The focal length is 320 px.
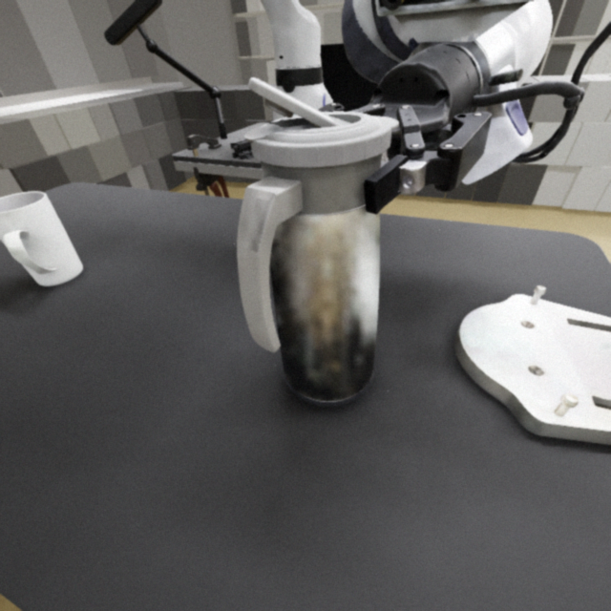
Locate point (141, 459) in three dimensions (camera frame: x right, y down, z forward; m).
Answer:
(-0.148, 0.139, 0.285)

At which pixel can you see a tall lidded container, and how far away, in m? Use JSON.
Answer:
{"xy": [309, 204], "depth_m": 0.188}

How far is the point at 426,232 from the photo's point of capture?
0.58m

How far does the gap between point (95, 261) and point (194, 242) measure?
17.3 cm

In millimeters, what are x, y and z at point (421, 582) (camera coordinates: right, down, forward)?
(77, 185, 210)

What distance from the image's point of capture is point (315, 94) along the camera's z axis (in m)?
0.77

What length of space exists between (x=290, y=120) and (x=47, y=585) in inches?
14.12

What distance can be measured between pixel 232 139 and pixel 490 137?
2.995ft

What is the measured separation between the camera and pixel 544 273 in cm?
46.7

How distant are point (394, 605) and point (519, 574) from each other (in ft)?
0.29

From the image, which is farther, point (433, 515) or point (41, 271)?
point (41, 271)

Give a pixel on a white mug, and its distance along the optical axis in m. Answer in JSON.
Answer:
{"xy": [52, 251], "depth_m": 0.485}

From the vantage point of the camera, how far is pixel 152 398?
335 millimetres

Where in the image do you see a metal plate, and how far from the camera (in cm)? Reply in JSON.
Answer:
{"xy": [571, 400], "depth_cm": 25.9}

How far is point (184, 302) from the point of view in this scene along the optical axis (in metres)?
0.46

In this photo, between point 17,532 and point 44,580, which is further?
point 17,532

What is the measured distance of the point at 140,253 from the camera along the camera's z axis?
0.58 meters

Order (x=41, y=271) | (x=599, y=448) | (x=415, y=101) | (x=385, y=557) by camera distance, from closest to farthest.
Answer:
(x=385, y=557) < (x=415, y=101) < (x=599, y=448) < (x=41, y=271)

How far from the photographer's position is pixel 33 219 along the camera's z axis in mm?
452

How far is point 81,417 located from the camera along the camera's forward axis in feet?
1.05
